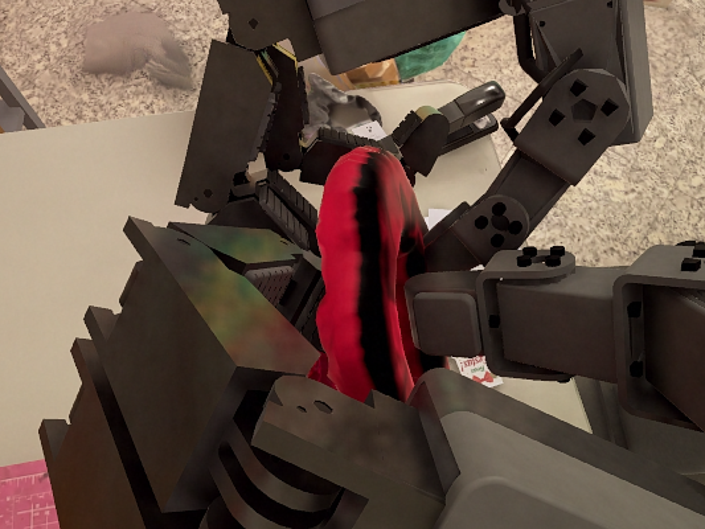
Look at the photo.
Q: please estimate depth for pixel (148, 525)
(a) 53 mm
(b) 120 mm
(c) 80 mm
(d) 35 mm
A: (c)
Q: If I'm looking through this camera, how far away is pixel (654, 101)?
(a) 10799 mm
(b) 5732 mm
(c) 3043 mm
(d) 1615 mm
A: (d)
Q: Please report the distance between the lens and pixel (80, 476).
(a) 60 mm
(b) 101 mm
(c) 170 mm
A: (b)
